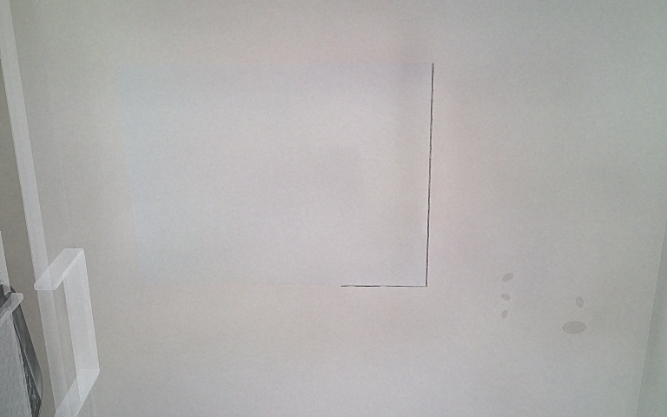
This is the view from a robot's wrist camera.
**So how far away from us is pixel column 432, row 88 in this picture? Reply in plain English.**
The camera is separated from pixel column 432, row 88 by 7.5 cm.

